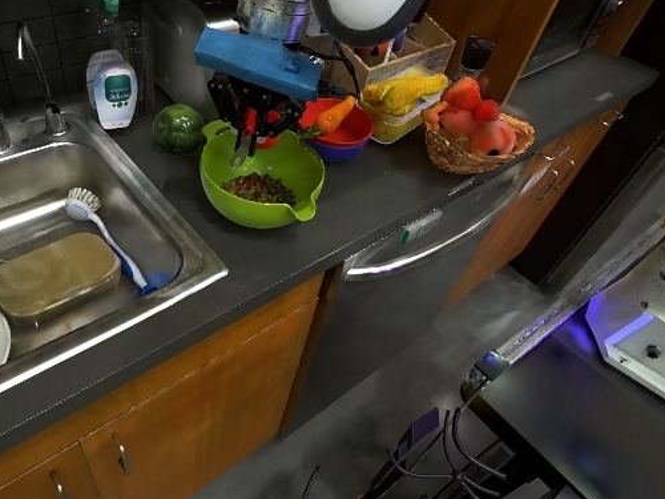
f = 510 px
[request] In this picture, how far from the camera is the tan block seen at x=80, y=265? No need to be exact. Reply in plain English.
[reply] From the lens, the tan block seen at x=80, y=265 is about 76 cm away.
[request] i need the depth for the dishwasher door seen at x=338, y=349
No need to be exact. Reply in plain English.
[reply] The dishwasher door seen at x=338, y=349 is at a depth of 111 cm.
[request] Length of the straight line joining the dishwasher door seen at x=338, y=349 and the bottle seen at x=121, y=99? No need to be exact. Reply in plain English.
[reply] The distance separating the dishwasher door seen at x=338, y=349 and the bottle seen at x=121, y=99 is roughly 67 cm.
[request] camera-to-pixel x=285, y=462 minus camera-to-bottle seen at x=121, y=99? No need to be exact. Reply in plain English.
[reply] Taking the bottle seen at x=121, y=99 as the reference, pixel x=285, y=462 is farther away by 58 cm.
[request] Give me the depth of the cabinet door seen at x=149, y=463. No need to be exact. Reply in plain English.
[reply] The depth of the cabinet door seen at x=149, y=463 is 87 cm.
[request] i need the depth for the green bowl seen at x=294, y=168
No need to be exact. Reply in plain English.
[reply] The green bowl seen at x=294, y=168 appears at a camera distance of 83 cm.
